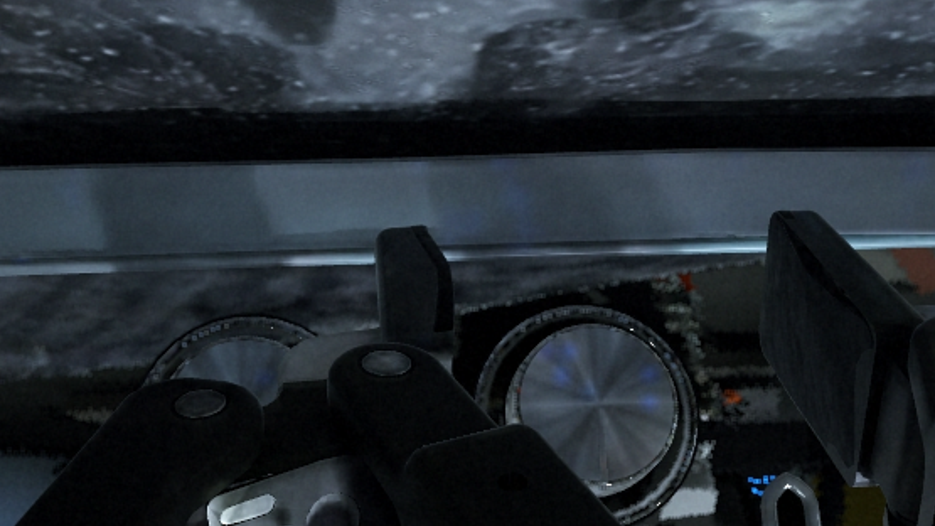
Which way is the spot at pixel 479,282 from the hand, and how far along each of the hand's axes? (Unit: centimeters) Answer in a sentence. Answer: Move the gripper 1.2 cm left, 1.7 cm down and 3.4 cm forward.
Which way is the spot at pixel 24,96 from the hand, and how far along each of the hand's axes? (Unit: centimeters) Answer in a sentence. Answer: Move the gripper 8.9 cm left, 1.3 cm up and 4.9 cm forward.
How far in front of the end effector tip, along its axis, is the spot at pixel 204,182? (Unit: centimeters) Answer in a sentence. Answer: I'd say 4.5 cm.
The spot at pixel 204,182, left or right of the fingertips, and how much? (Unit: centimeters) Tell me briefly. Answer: 5.9 cm left, roughly.
